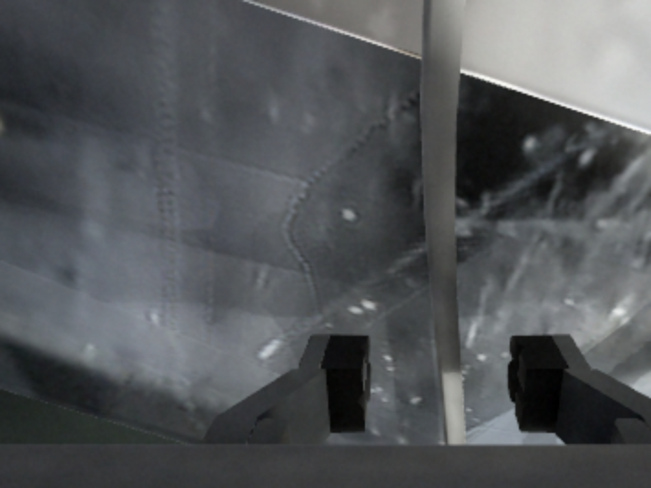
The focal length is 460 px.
<question>Quick one: depth of point x=571, y=43 (centimetres)?</question>
<answer>8.3</answer>
<question>If I'm looking through this camera, how far away is point x=281, y=477 (centimetres)?</question>
<answer>6.5</answer>
<question>Depth to point x=450, y=353, please. [centimetres]</question>
<answer>11.2</answer>
<question>I need to know which of point x=444, y=281 and point x=43, y=485 is farther from the camera.</question>
<answer>point x=444, y=281</answer>
<question>how far away is point x=510, y=37 from the camera in this shot
[centimetres]</question>
<answer>8.5</answer>
<question>Measure how far point x=510, y=37 and point x=450, y=353 are from each other. [centimetres]</question>
<answer>7.4</answer>
<question>Find the distance between point x=461, y=26 and the camera. [centimetres]</question>
<answer>7.1</answer>
